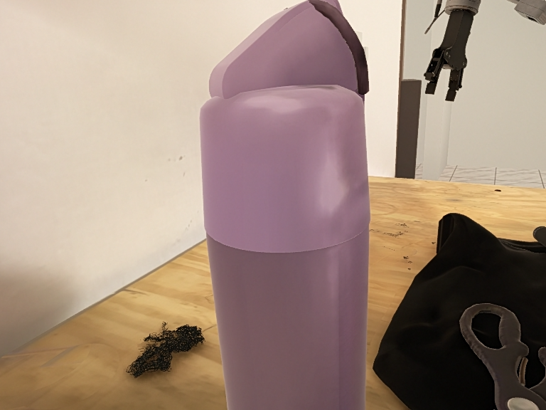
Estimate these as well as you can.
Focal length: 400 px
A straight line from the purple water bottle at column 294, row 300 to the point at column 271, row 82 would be 78 mm long.
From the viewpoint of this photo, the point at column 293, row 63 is 143 mm away.
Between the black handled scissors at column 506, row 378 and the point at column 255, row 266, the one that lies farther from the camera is the black handled scissors at column 506, row 378.
